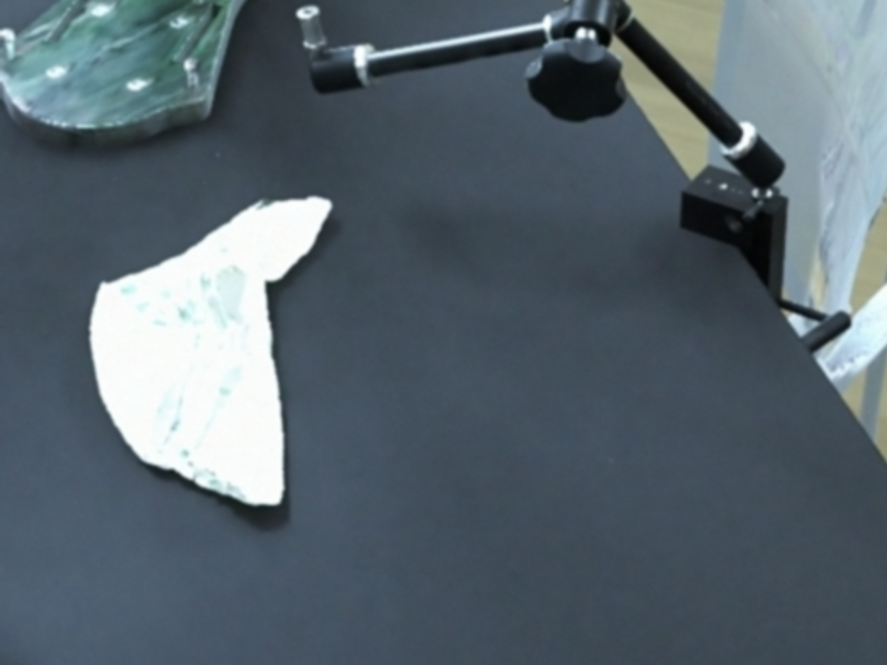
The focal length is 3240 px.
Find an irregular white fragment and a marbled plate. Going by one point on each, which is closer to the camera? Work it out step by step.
Irregular white fragment: at (163, 336), depth: about 238.0 cm
Marbled plate: at (143, 17), depth: about 271.7 cm
Depths: 238.0 < 271.7
Answer: irregular white fragment
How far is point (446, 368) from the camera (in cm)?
236.8
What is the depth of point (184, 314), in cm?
240.0
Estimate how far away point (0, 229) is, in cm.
249.6
